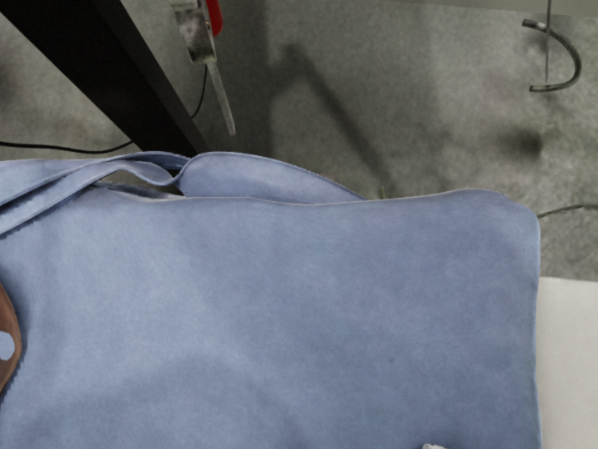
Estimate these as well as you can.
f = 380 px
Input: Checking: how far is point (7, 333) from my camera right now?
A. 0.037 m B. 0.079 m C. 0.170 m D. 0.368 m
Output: C
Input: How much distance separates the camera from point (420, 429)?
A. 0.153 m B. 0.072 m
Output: A
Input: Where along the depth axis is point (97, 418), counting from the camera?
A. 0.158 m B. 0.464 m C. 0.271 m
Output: A
